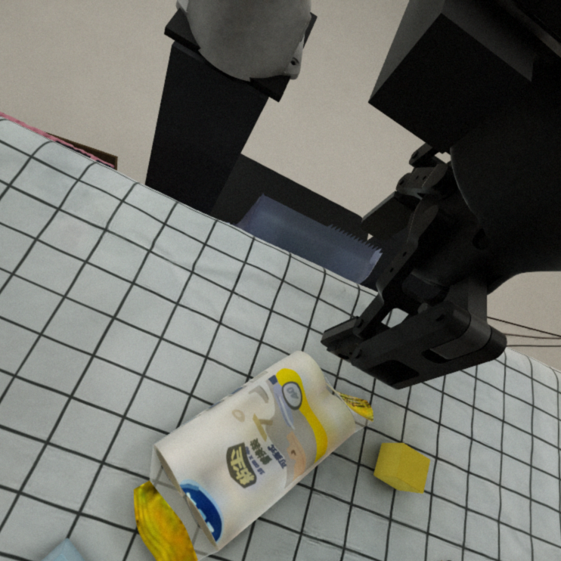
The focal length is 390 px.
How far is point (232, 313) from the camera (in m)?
0.410
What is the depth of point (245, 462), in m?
0.320
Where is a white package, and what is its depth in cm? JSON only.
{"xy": [237, 479], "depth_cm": 31.3}
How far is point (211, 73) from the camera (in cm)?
52.5
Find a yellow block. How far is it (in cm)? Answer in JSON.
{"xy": [413, 473], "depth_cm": 38.2}
